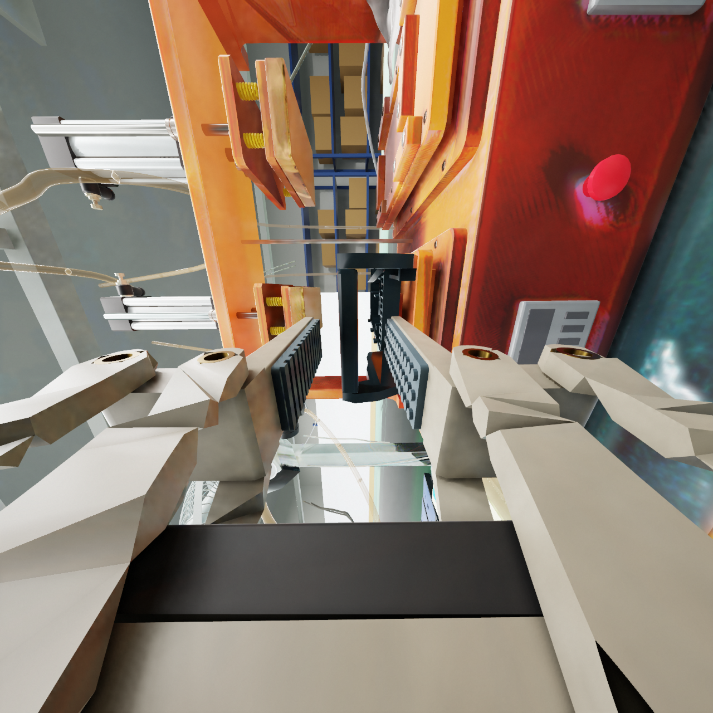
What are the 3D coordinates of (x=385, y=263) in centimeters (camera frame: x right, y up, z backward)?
(1.2, 4.0, -9.0)

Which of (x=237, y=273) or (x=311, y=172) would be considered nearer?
(x=237, y=273)

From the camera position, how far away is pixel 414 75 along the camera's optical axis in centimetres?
14.8

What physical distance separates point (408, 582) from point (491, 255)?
165 millimetres

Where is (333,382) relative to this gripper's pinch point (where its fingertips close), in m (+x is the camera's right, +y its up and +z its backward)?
(-0.034, -0.051, -0.228)

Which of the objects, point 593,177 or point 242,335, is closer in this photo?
point 593,177

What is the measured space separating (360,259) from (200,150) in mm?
242

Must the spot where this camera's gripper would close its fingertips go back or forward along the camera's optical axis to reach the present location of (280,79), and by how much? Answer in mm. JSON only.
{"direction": "forward", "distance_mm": 73}

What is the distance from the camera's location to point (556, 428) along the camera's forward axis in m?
0.02

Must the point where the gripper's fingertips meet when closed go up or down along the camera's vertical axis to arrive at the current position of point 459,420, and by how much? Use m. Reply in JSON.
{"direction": "down", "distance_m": 0.021}

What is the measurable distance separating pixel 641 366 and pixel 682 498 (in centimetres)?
8.1

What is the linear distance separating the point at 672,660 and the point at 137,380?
59 millimetres

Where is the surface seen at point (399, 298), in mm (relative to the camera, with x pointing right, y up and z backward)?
(33, 44, -159)

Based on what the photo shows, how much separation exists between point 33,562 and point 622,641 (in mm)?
30

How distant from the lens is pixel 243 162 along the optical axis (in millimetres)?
194

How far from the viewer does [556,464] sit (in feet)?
0.06

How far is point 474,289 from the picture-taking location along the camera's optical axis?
0.14 meters

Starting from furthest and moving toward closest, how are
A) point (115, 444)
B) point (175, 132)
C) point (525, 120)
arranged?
point (175, 132), point (525, 120), point (115, 444)

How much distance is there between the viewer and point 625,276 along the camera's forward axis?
137 mm

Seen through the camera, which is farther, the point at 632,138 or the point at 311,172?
the point at 311,172

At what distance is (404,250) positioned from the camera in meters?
0.31

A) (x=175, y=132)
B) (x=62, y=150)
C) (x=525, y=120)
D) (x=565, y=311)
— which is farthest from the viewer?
(x=62, y=150)

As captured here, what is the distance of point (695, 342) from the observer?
12.0 cm

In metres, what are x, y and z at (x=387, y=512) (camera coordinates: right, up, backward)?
(0.199, -0.986, -1.314)

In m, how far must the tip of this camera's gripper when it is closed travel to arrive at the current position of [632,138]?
0.19

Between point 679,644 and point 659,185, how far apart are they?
228 millimetres

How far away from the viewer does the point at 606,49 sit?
103 mm
